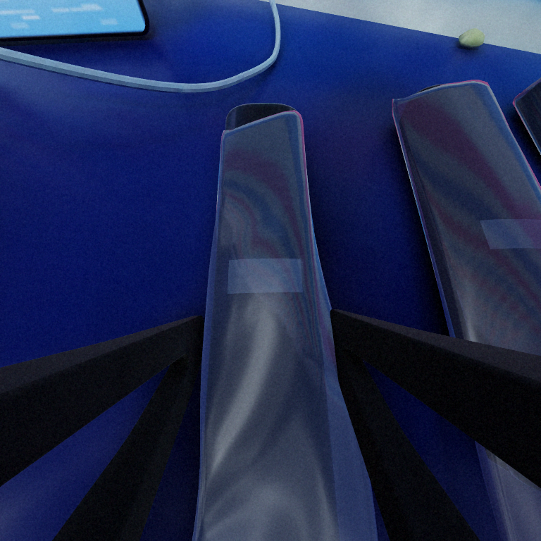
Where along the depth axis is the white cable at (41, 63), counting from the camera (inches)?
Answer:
2.7 inches
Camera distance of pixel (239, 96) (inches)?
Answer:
4.7 inches
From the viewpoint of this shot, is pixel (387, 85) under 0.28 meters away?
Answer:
Yes
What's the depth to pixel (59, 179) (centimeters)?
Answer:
10.0 centimeters
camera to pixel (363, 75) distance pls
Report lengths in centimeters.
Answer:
12.4 centimeters
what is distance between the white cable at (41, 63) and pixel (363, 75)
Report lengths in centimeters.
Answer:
17.5 centimeters
